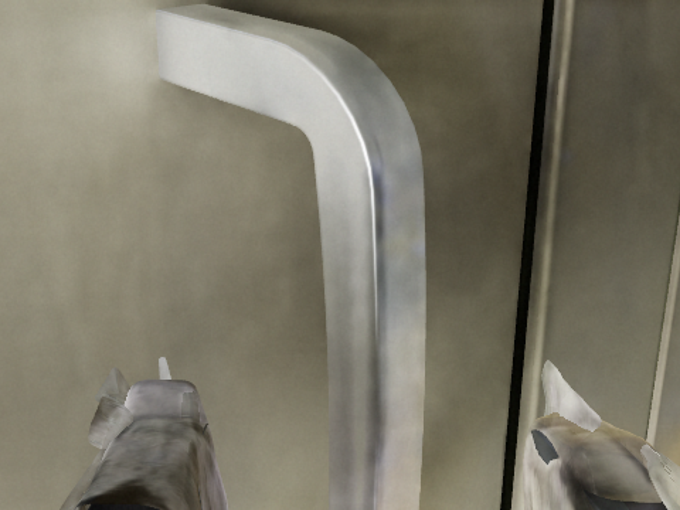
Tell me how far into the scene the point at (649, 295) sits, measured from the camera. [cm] 25.8 centimetres
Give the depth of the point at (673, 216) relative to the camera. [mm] 260 millimetres
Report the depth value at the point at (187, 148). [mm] 111 millimetres
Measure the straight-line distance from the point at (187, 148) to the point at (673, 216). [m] 0.185 metres
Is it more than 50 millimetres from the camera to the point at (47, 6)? yes
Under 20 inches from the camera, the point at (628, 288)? yes
